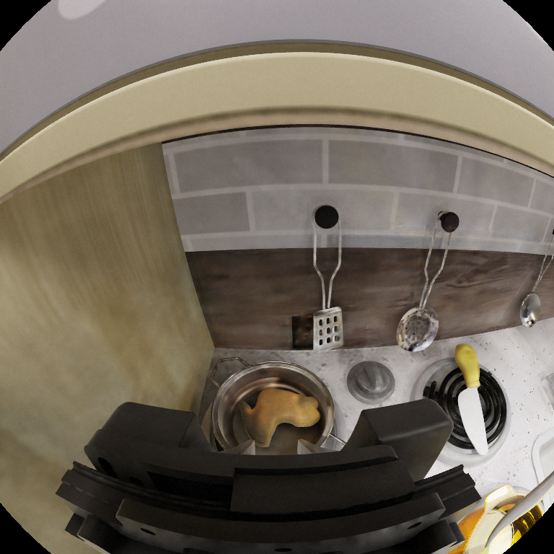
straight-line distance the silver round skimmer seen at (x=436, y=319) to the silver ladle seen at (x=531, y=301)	0.189m
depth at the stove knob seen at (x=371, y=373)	0.223m
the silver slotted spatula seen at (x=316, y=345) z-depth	0.232m
